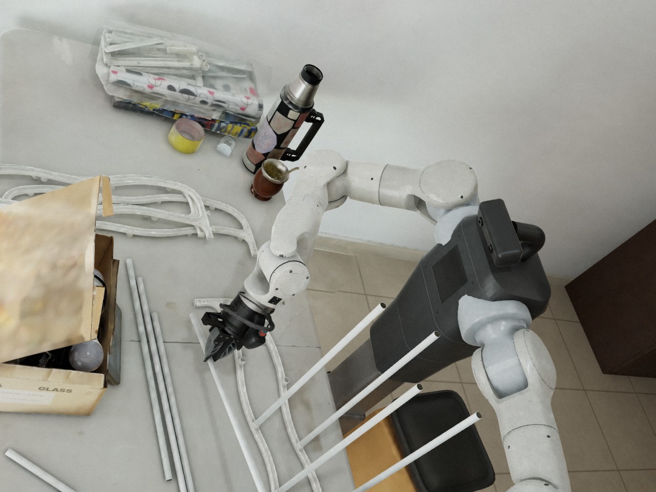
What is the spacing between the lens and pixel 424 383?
2.808m

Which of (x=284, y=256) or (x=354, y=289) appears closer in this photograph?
(x=284, y=256)

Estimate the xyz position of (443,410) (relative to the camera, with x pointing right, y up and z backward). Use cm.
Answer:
(33.6, -47.9, -206.9)

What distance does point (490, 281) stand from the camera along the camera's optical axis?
1.279 m

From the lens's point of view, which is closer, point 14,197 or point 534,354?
point 534,354

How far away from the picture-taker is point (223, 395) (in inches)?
53.33

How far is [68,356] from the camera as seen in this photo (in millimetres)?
1285

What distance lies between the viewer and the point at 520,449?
1127 mm

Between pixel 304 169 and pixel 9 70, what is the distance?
2.580 feet

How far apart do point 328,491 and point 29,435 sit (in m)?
0.606

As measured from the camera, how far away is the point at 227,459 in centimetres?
141.5

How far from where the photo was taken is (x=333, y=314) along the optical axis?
109.30 inches

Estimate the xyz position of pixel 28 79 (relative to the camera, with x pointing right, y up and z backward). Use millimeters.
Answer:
(-730, 406, -1731)

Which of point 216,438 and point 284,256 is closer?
point 284,256

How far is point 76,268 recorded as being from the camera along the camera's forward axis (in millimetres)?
1171

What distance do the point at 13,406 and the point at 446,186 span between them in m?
0.910

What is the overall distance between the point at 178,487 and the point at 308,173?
68.4 centimetres
